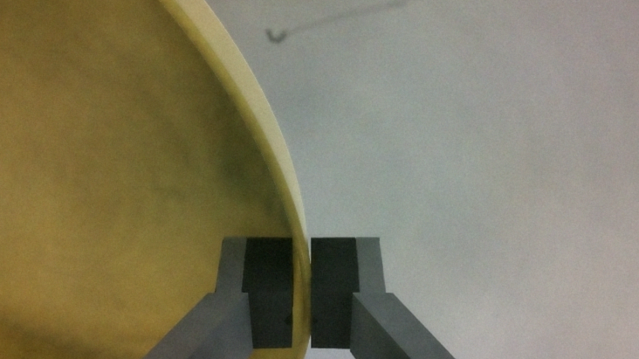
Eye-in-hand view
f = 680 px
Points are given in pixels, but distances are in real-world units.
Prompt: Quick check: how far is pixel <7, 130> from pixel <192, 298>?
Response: 2.6 in

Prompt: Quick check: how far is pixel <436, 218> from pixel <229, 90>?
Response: 8.1 in

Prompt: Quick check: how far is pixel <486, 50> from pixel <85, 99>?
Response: 5.8 in

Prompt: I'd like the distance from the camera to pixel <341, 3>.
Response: 9.9 in

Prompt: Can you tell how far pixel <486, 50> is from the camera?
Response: 9.6 in

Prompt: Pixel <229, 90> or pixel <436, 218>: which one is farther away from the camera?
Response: pixel <436, 218>

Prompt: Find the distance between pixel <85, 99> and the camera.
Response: 6.1 in

